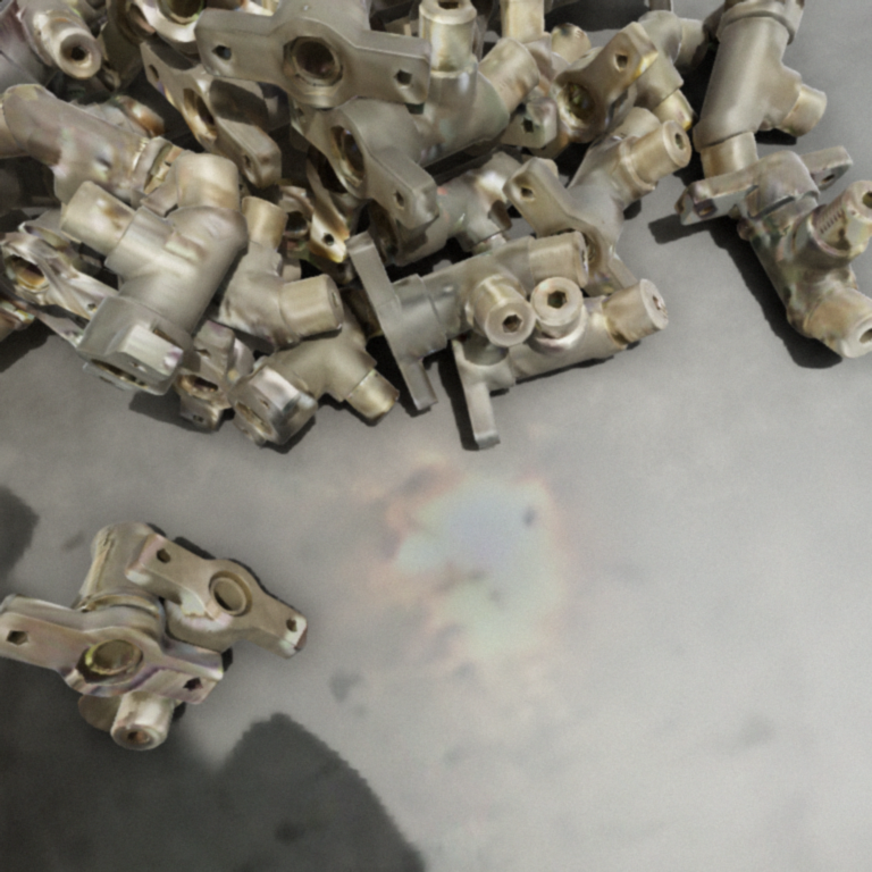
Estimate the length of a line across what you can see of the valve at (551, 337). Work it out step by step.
Real span ≈ 3.7 cm
Endpoints: (465, 398), (621, 289)
Apparent span = √((621 - 465)² + (398 - 289)²) = 190 px
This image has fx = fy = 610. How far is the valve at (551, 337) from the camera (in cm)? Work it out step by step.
Distance from the camera = focal length · real span / apparent span = 610 · 3.7 / 190 = 11.9 cm
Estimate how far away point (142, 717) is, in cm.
10.4
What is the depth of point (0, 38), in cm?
12.4
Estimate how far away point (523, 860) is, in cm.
10.9
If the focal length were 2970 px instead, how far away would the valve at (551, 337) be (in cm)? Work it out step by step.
Distance from the camera = focal length · real span / apparent span = 2970 · 3.7 / 190 = 57.8 cm
